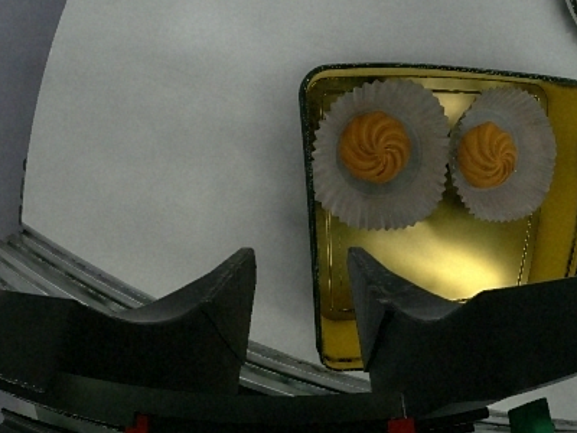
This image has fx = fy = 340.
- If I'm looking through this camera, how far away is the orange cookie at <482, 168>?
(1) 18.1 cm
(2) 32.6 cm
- (1)
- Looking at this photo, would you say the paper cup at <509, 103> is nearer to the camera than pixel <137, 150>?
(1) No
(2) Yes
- (2)
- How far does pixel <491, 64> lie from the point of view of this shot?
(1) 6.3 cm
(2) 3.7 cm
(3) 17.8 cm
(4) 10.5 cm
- (3)
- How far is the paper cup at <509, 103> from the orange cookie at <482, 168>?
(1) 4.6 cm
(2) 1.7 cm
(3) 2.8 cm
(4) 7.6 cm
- (1)
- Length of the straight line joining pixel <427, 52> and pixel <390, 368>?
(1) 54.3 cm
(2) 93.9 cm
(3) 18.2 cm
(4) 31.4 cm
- (3)
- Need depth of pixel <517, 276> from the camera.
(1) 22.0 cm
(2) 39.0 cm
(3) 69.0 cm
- (1)
